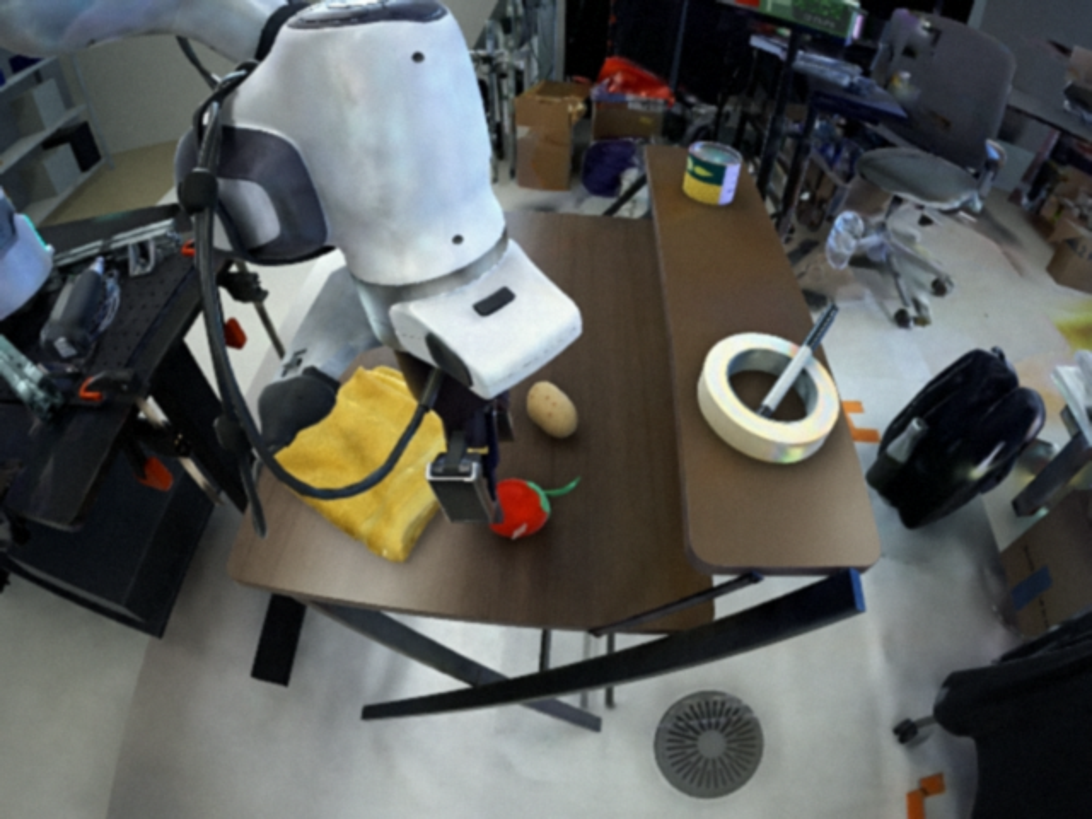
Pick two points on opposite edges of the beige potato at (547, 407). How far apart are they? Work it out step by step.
Actual size: about 6.1 cm
Edges: (530, 390), (573, 432)
Size in the image = sqrt((573 - 530)^2 + (432 - 390)^2) = 60 px
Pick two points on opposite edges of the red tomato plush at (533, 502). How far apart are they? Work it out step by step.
Actual size: about 4.3 cm
Edges: (533, 482), (535, 532)
Size in the image = sqrt((535 - 533)^2 + (532 - 482)^2) = 50 px
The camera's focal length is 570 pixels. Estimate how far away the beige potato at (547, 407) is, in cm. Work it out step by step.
Depth = focal length * actual size / size in the image = 570 * 6.1 / 60 = 58.0 cm
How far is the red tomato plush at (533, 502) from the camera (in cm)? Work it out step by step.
Depth = focal length * actual size / size in the image = 570 * 4.3 / 50 = 49.0 cm
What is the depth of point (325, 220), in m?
0.243
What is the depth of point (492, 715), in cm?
100.8
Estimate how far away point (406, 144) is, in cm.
20.9
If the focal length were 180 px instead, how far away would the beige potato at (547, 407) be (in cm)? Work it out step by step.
Depth = focal length * actual size / size in the image = 180 * 6.1 / 60 = 18.3 cm
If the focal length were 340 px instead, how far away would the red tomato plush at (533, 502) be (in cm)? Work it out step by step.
Depth = focal length * actual size / size in the image = 340 * 4.3 / 50 = 29.2 cm
